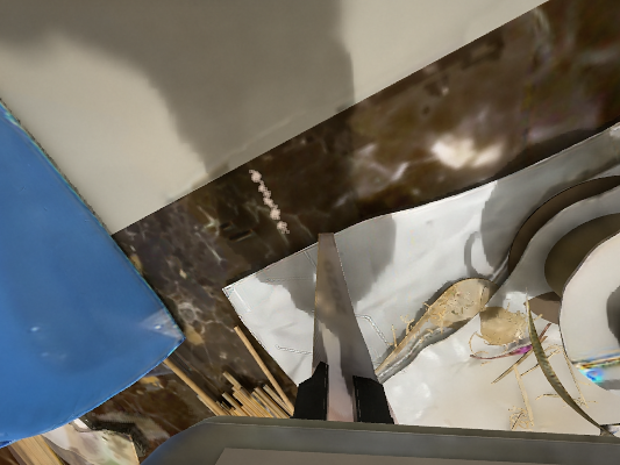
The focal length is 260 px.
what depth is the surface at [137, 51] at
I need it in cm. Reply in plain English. Looking through the camera, the surface at [137, 51] is about 14.0 centimeters away.
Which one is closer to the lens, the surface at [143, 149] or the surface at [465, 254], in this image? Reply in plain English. Measured from the camera, the closer of the surface at [143, 149] and the surface at [465, 254] is the surface at [465, 254].
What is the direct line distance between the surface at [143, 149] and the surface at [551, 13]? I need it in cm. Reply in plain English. A string stretched from the surface at [143, 149] to the surface at [551, 13] would measure 20.1 centimeters.
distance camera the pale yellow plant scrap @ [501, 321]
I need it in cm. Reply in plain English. The range from the camera to the pale yellow plant scrap @ [501, 321] is 12.5 centimeters.
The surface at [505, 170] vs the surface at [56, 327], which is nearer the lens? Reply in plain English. Between the surface at [505, 170] and the surface at [56, 327], the lens is nearest to the surface at [505, 170].
